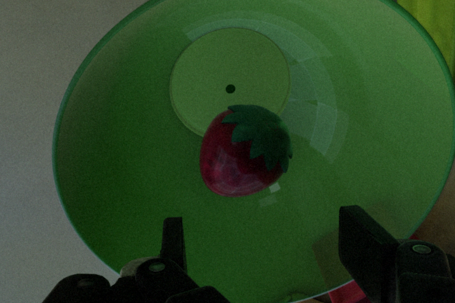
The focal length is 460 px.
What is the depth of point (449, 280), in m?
0.101
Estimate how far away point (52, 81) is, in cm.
24.4
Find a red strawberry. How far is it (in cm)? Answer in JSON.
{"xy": [227, 168], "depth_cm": 22.3}
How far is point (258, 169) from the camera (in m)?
0.220
